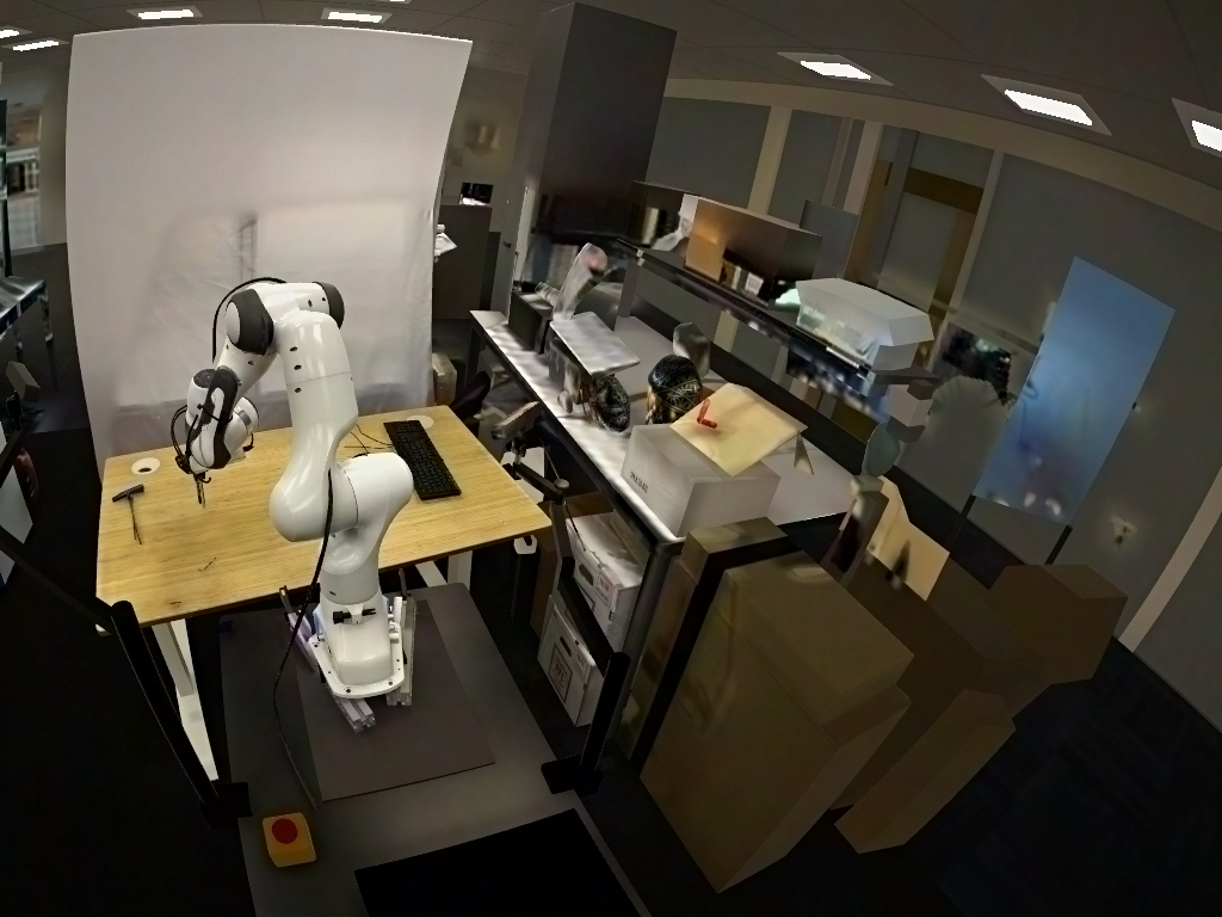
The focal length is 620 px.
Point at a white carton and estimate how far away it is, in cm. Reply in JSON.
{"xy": [695, 487], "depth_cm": 145.3}
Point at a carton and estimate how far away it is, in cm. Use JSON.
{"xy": [779, 588], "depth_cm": 135.7}
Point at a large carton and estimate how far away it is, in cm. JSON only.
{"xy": [710, 695], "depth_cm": 145.1}
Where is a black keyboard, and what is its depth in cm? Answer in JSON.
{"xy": [423, 453], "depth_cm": 184.8}
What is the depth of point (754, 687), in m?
1.305
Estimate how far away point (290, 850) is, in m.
0.715
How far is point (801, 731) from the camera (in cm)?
117.8
